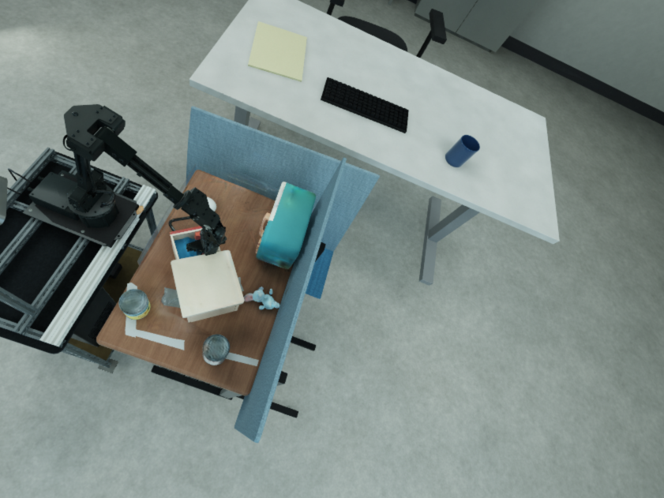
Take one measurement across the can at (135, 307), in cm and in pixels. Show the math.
Real span ≈ 8.0 cm
Edge pixels: (127, 290), (141, 318)
Span in the image = √((141 - 127)² + (318 - 290)²) = 31 px
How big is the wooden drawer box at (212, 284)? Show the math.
Real span ≈ 14.9 cm
Edge pixels: (176, 292), (238, 279)
Span in the image = √((238 - 176)² + (292 - 279)²) = 63 px
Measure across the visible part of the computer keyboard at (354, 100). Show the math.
Real span ≈ 35.5 cm
Edge pixels: (323, 88), (407, 121)
Span in the image = √((407 - 323)² + (121 - 88)²) = 90 px
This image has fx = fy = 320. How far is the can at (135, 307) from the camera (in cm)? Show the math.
Depth = focal length × real span / span in the image = 320 × 8.0 / 31 = 82.6 cm
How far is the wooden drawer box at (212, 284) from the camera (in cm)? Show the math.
Depth = focal length × real span / span in the image = 320 × 14.9 / 63 = 75.7 cm
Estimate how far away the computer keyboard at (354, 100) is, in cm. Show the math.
Depth = focal length × real span / span in the image = 320 × 35.5 / 90 = 126.2 cm
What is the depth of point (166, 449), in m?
1.266
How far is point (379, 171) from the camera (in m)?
2.170
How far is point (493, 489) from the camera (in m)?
1.509
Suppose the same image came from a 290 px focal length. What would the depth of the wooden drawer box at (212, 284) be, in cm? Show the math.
Depth = focal length × real span / span in the image = 290 × 14.9 / 63 = 68.6 cm
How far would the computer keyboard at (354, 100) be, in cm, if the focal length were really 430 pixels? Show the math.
Depth = focal length × real span / span in the image = 430 × 35.5 / 90 = 169.6 cm
